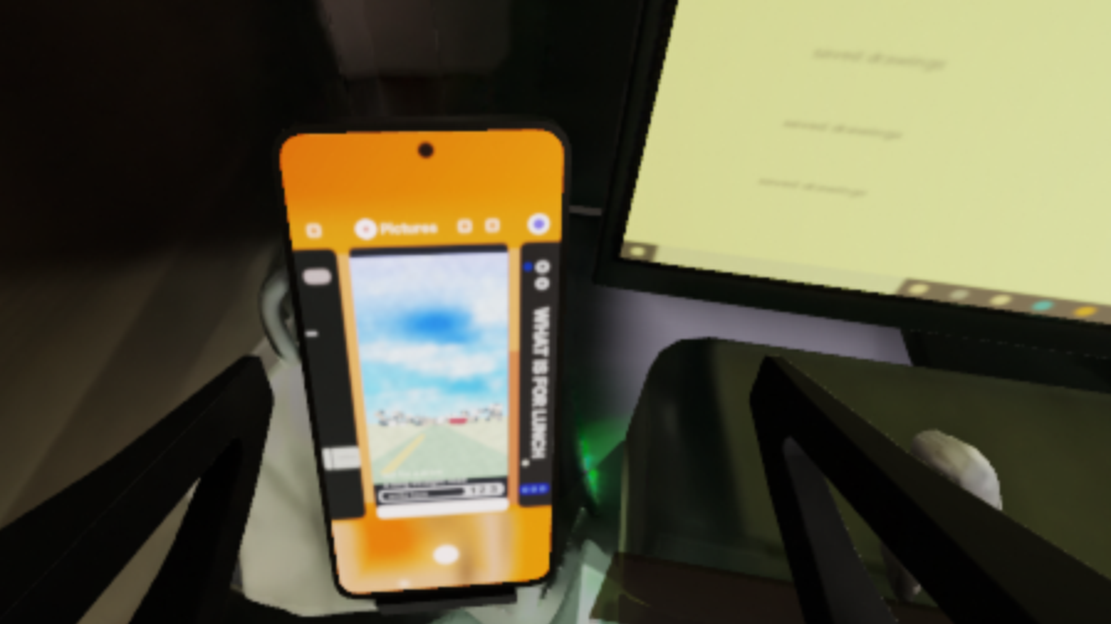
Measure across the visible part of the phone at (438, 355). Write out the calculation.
Actual size: about 8.0 cm
Opposite edges: (299, 358), (563, 354)
Size in the image = sqrt((563 - 299)^2 + (358 - 354)^2) = 264 px
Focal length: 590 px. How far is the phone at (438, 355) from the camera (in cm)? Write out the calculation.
Distance from the camera = focal length * actual size / size in the image = 590 * 8.0 / 264 = 17.9 cm
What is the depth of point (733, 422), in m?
0.178
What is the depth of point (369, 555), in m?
0.205
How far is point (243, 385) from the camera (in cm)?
10.7
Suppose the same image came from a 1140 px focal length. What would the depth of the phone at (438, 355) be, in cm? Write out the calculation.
Distance from the camera = focal length * actual size / size in the image = 1140 * 8.0 / 264 = 34.5 cm
